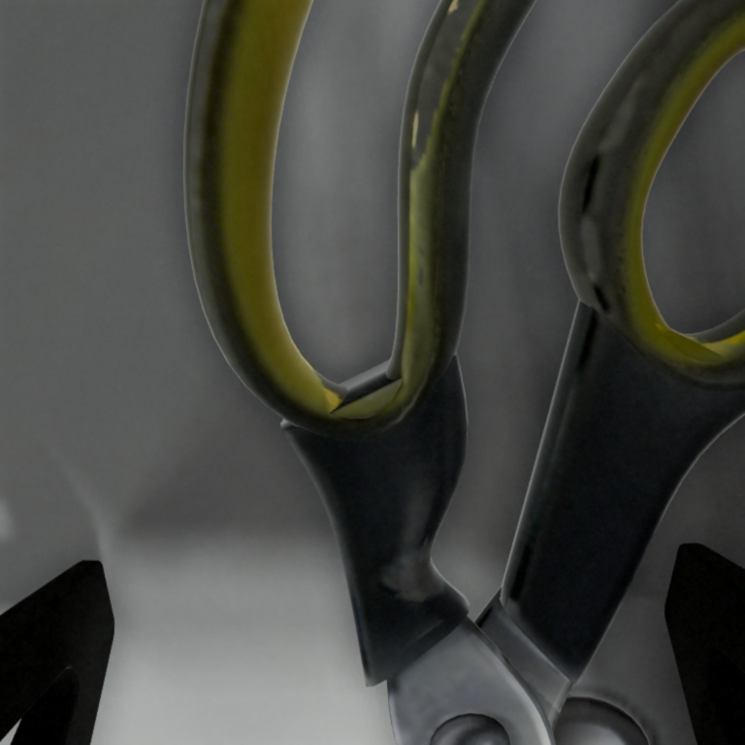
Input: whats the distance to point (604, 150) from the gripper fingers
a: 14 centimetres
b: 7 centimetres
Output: b
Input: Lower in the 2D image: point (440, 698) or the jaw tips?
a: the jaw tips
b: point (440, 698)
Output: b
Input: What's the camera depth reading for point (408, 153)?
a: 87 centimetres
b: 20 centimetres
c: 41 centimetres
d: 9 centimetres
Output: d
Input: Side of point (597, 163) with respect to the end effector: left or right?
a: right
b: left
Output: a
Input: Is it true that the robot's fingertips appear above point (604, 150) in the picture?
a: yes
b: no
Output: b
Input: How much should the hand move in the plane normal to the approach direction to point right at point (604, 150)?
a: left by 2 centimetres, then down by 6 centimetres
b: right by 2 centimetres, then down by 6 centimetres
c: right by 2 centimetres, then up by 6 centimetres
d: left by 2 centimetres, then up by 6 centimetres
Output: c
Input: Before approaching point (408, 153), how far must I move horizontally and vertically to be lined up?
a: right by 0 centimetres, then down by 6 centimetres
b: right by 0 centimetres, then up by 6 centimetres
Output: b
